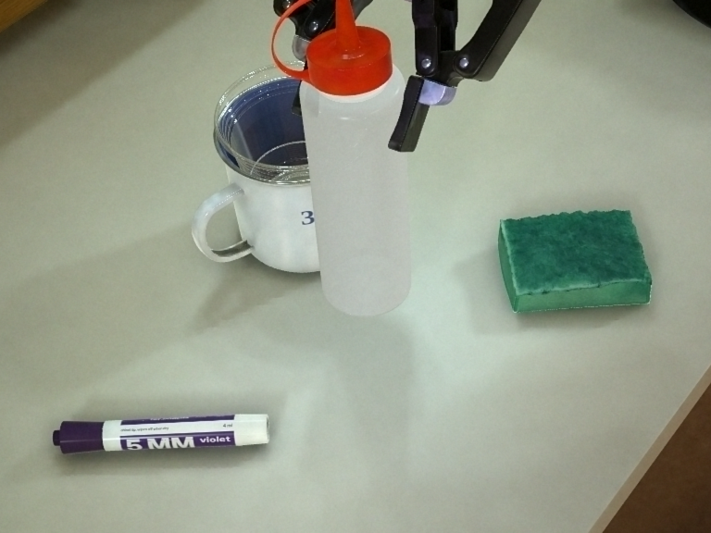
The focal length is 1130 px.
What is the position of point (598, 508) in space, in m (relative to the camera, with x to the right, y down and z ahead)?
(0.127, 0.127, 0.599)

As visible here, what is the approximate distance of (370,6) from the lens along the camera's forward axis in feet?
2.973

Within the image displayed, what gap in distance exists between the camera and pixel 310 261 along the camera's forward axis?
70.6 centimetres

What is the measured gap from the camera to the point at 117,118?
2.729 feet

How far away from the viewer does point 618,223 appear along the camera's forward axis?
706 millimetres

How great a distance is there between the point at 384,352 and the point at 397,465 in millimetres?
79

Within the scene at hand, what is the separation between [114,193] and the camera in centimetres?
77.9

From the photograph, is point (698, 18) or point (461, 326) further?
point (698, 18)

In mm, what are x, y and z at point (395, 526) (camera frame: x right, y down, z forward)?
(21, 137, 598)

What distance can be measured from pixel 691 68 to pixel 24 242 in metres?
0.490

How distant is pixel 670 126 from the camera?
793 millimetres

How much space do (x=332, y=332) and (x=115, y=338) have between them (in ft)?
0.441

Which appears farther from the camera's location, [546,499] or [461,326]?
[461,326]

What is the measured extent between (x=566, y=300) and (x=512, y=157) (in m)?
0.137

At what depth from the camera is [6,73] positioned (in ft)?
2.874

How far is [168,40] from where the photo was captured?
0.892 meters

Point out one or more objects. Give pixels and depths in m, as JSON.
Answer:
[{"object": "squeeze bottle", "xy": [357, 224], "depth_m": 0.595}, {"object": "green sponge", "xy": [544, 258], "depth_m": 0.691}]

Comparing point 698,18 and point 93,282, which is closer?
point 93,282
